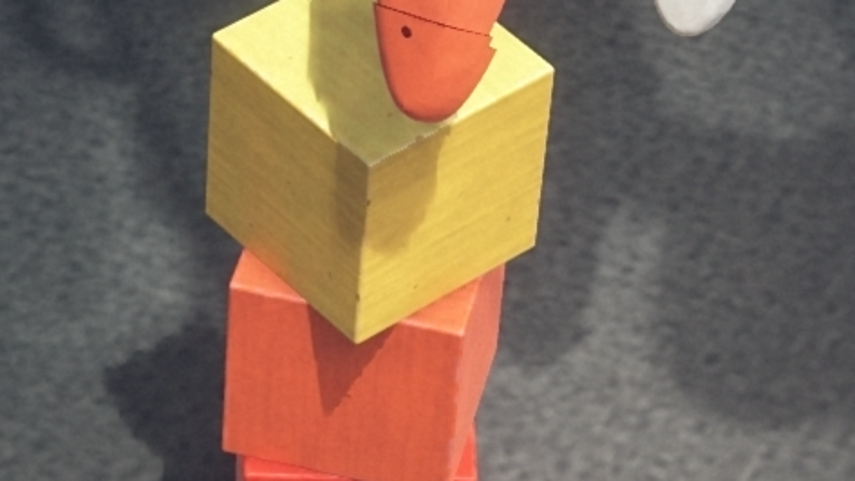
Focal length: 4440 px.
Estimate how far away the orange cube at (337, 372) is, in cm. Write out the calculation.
True span ≈ 3.5 cm
Endpoints: (226, 366), (484, 382)
Span in pixels = √((484 - 226)² + (382 - 366)²) = 258 px
Distance from the camera = focal length × true span / span in pixels = 4440 × 3.5 / 258 = 60.2 cm
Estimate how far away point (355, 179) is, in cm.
52.3
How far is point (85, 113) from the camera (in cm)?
65.8
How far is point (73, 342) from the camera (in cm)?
62.3
